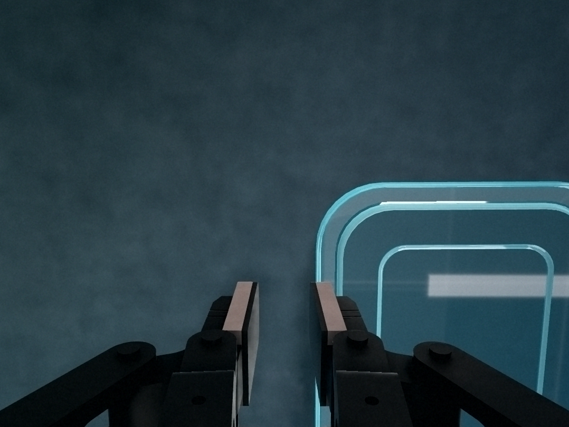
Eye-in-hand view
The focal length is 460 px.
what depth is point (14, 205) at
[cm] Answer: 18.2
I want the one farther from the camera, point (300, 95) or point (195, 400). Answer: point (300, 95)
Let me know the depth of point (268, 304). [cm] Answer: 19.0
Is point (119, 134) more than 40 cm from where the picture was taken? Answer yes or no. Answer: no
